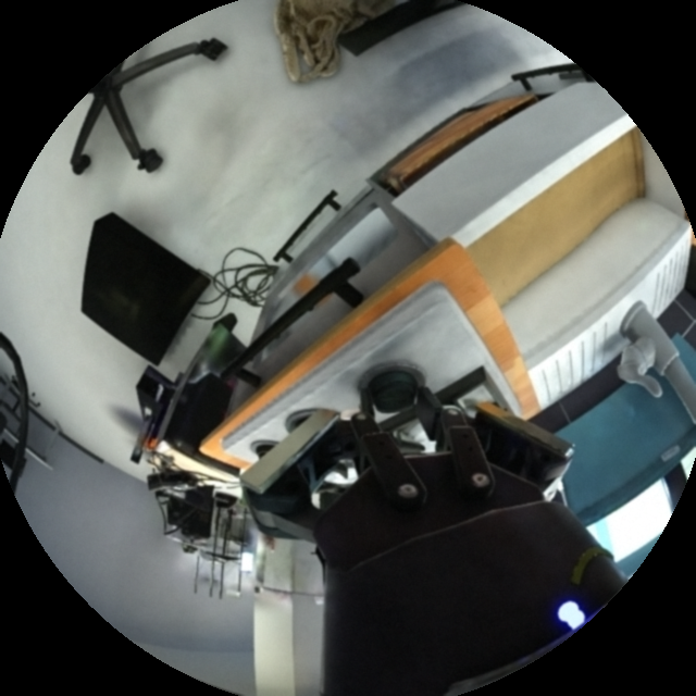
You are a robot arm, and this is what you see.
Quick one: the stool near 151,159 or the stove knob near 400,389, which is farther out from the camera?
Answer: The stool is further away.
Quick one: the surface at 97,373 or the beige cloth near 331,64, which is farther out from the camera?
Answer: The surface at 97,373 is further away.
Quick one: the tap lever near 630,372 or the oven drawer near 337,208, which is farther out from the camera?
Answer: The oven drawer is further away.
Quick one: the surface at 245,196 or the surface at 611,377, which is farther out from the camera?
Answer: The surface at 245,196 is further away.
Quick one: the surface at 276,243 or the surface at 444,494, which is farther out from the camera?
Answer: The surface at 276,243 is further away.
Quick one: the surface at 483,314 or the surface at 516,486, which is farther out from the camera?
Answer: The surface at 483,314 is further away.
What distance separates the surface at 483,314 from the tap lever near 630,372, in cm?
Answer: Best guess: 18.7 cm.
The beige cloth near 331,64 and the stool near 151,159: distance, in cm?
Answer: My estimate is 51.6 cm.
